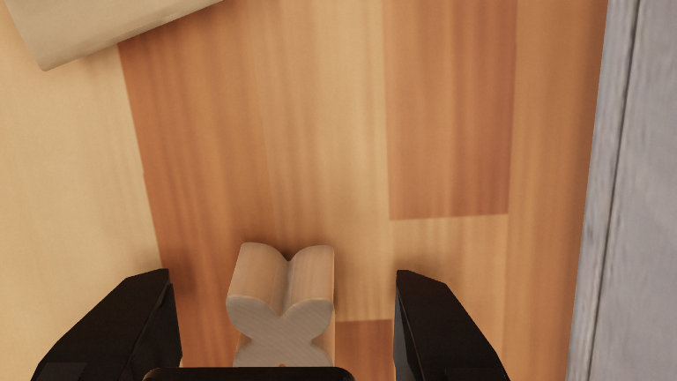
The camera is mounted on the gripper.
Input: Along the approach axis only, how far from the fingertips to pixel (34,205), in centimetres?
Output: 1.6 cm
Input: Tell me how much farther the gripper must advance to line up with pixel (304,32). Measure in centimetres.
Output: 1.6 cm
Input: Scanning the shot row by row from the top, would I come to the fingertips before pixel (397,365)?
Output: yes
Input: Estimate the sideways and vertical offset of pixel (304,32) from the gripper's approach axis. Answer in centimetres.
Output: right 0.4 cm, then up 6.4 cm
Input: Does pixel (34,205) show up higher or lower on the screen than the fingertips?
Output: higher
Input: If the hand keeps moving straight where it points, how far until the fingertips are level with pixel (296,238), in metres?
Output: 0.016 m
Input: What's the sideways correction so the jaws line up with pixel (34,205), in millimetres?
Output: left 64 mm
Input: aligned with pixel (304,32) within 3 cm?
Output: no
